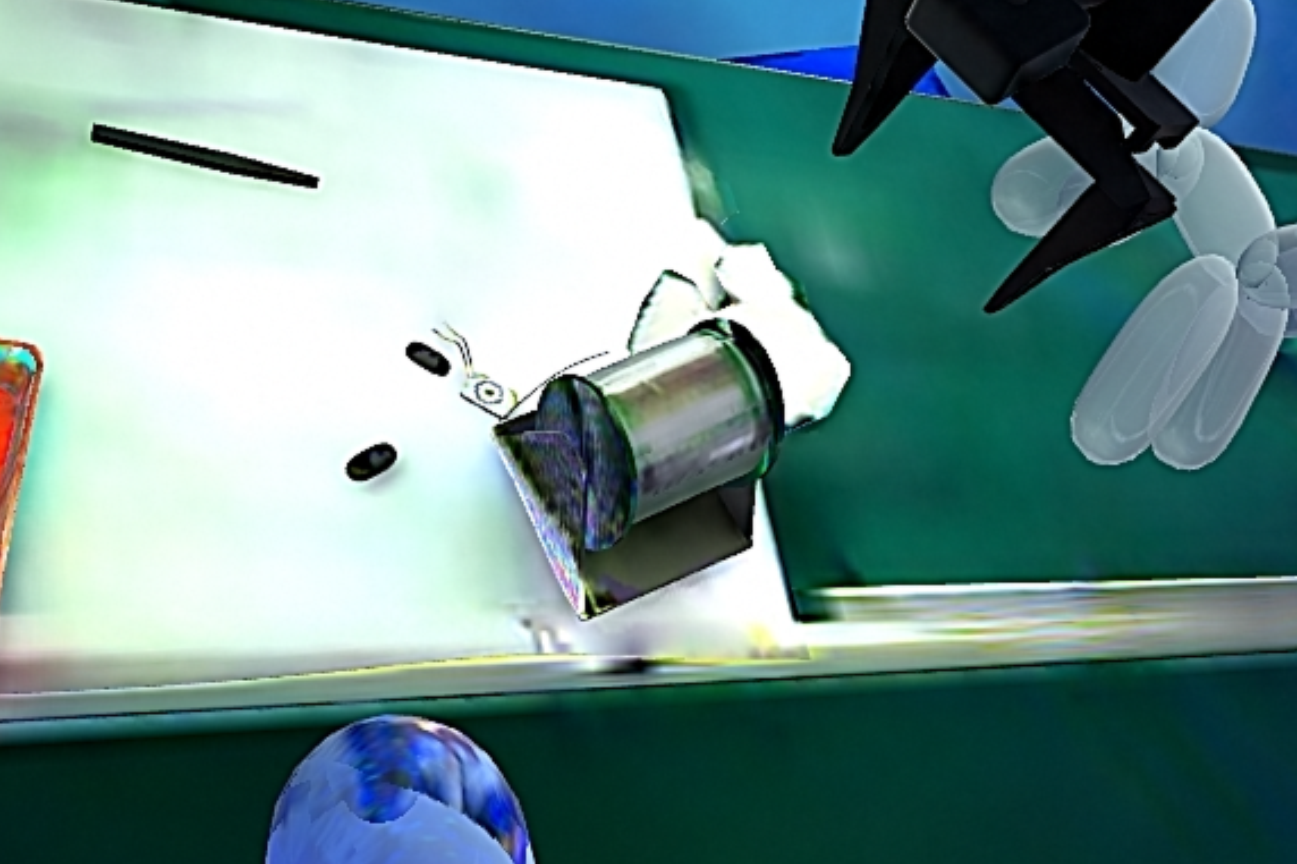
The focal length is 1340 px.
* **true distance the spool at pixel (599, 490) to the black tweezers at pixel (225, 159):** 0.235 meters
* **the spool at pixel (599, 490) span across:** 0.113 meters
